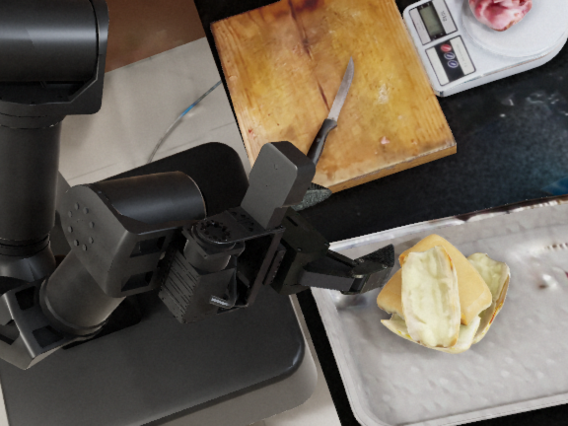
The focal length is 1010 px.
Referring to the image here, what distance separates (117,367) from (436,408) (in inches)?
37.42

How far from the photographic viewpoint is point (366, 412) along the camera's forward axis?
4.027 feet

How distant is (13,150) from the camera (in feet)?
3.438

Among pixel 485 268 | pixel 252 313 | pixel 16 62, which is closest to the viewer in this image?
pixel 16 62

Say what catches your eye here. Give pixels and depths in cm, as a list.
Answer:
- knife (340, 98): 144.5 cm

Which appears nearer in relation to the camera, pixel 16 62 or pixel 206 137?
pixel 16 62

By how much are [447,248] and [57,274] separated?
1.617ft

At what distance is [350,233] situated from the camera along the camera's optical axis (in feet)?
4.535

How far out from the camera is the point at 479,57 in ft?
4.724

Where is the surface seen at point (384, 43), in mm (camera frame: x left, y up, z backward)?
(-146, 248, -1480)

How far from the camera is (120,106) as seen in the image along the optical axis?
2.713 metres

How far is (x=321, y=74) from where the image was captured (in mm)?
1474

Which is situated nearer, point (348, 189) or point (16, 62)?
point (16, 62)

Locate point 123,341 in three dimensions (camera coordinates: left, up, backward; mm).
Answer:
(327, -263, -2070)

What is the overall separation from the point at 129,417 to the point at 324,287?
1.115 metres

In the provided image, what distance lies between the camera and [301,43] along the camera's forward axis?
1.504 metres

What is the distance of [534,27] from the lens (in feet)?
4.725

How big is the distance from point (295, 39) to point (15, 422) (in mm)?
1017
